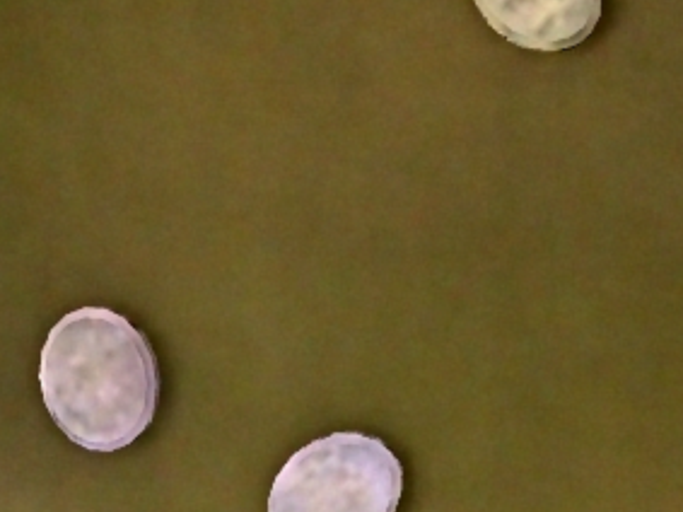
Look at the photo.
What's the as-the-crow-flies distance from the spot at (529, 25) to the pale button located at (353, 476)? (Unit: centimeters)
4.2 centimeters
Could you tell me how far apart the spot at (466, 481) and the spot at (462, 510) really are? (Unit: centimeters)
0.3 centimeters
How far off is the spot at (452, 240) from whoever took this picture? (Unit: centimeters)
12.2 centimeters
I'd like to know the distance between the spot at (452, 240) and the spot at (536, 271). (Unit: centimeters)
0.8 centimeters
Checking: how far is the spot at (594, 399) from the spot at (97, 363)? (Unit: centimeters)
4.4 centimeters
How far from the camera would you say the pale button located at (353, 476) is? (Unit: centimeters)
12.1 centimeters
